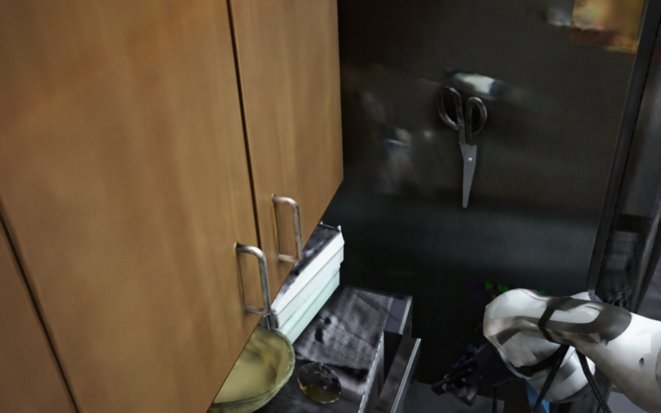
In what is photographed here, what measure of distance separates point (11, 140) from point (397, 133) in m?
0.764

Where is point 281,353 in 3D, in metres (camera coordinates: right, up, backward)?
(-0.077, -0.230, -1.056)

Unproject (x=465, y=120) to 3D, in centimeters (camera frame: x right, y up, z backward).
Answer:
(21.3, 13.6, -106.7)

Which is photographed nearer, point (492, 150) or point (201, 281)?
point (201, 281)

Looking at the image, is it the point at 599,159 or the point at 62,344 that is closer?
the point at 62,344

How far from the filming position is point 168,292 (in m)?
0.656

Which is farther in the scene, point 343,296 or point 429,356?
point 429,356

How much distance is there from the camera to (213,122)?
0.694m

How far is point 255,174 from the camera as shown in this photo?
812 millimetres

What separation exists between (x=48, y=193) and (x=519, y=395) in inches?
44.96

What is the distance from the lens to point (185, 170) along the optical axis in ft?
2.140

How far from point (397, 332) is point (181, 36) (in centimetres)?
69.1

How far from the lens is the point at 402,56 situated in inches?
40.95

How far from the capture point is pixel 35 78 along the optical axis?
44.4 centimetres

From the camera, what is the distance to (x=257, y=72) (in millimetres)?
775

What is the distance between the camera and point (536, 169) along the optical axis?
42.23 inches

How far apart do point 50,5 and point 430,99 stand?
709 mm
